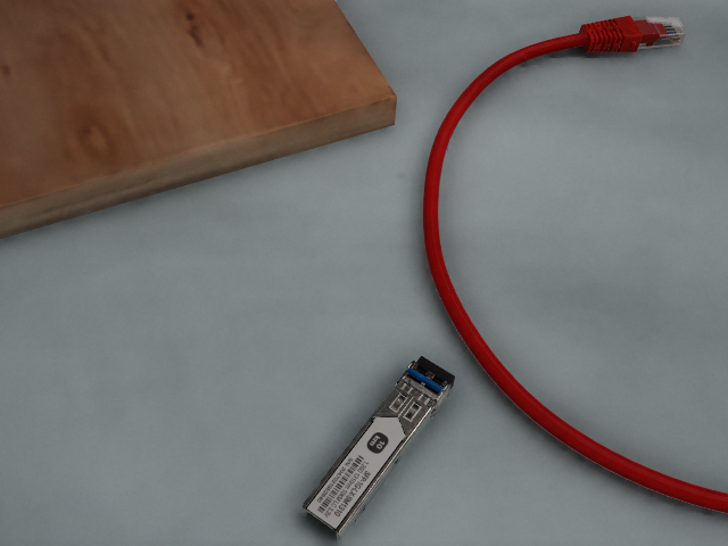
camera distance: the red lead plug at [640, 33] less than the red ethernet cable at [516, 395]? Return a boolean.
false
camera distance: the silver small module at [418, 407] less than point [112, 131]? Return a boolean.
true
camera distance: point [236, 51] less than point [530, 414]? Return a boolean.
false
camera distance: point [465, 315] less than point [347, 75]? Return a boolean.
true
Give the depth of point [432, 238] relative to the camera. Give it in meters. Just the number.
0.305
